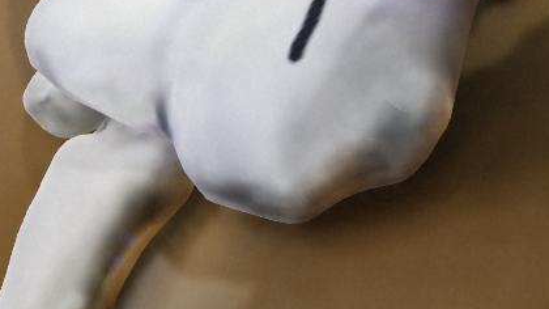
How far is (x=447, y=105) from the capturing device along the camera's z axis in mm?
70

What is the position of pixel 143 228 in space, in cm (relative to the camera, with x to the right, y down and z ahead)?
(-3.6, 1.9, 12.4)

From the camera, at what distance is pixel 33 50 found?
4.40 inches

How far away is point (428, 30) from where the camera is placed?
7.4cm

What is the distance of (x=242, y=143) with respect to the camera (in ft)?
0.275

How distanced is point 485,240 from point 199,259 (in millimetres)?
61

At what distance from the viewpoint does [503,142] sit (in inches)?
3.27

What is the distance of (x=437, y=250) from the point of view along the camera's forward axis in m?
0.077

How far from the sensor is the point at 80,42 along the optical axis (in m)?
0.102

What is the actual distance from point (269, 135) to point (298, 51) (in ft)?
0.051

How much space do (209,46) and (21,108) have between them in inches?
5.49

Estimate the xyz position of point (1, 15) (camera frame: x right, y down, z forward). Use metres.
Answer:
(-0.121, -0.062, 0.182)

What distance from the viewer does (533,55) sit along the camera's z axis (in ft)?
0.306

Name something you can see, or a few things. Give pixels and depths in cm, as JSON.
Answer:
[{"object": "white cloth", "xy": [354, 101], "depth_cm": 7.4}]
